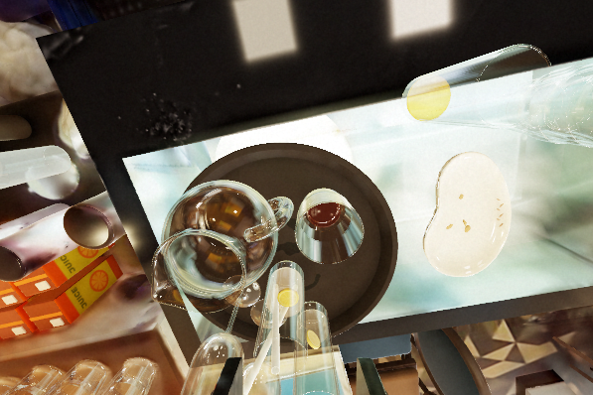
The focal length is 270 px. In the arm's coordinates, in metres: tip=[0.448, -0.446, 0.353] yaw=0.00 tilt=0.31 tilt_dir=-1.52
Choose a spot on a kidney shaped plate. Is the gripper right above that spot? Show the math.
Kidney shaped plate: at (484, 211)
Where the gripper would land: (296, 196)
Offset right in the picture ≈ 0.282 m
Offset up in the picture ≈ -0.023 m
Picture right, in the arm's axes = (cos(yaw), sin(yaw)) = (cos(0.00), sin(0.00)) = (1.000, 0.000)
Picture up, in the arm's axes = (-sin(yaw), cos(yaw)) = (0.000, 1.000)
Move = offset right * picture right + offset up * picture up = 0.282 * (1.000, 0.000) + (-0.023) * (0.000, 1.000) = (0.282, -0.023) m
Goal = tip + move = (0.448, -0.446) + (0.282, -0.023) = (0.730, -0.469) m
Distance to move = sqrt(0.282^2 + (-0.023)^2) = 0.283 m
Lined up (within 0.02 m)? 0.283 >= 0.02, so no
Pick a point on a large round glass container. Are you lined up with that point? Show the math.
Large round glass container: at (213, 236)
Where the gripper would land: (296, 196)
Offset right in the picture ≈ -0.079 m
Offset up in the picture ≈ 0.009 m (measured in the arm's xy plane; from this camera angle, the point appears below the landing spot)
Picture right, in the arm's axes = (cos(yaw), sin(yaw)) = (cos(0.00), sin(0.00)) = (1.000, 0.000)
Picture up, in the arm's axes = (-sin(yaw), cos(yaw)) = (0.000, 1.000)
Move = offset right * picture right + offset up * picture up = -0.079 * (1.000, 0.000) + 0.009 * (0.000, 1.000) = (-0.079, 0.009) m
Goal = tip + move = (0.448, -0.446) + (-0.079, 0.009) = (0.369, -0.437) m
Distance to move = sqrt((-0.079)^2 + 0.009^2) = 0.080 m
Lined up (within 0.02 m)? 0.080 >= 0.02, so no
